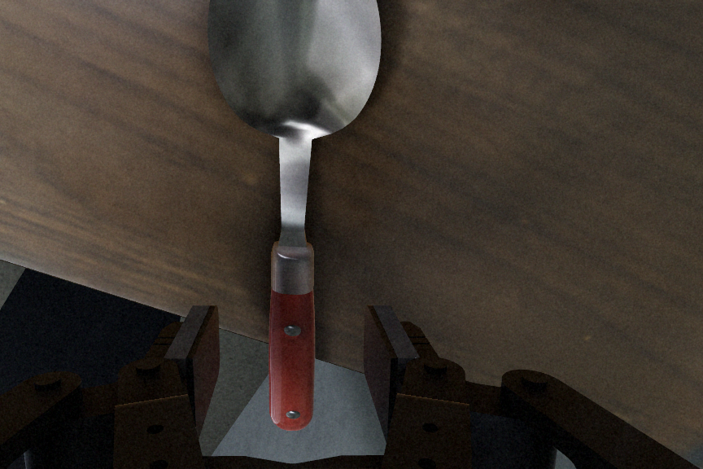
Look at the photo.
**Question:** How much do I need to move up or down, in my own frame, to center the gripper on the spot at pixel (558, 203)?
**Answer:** The end-effector-frame vertical offset from the gripper line to the spot at pixel (558, 203) comes out to 3.8 centimeters up.

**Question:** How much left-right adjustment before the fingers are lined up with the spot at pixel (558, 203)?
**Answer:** I need to move sideways to line up with the spot at pixel (558, 203), and the move is 8.1 centimeters to the right.

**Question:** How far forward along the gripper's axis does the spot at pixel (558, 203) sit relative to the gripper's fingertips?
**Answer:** Only counting the approach direction, the spot at pixel (558, 203) is forward of the fingertip plane by 1.6 centimeters.

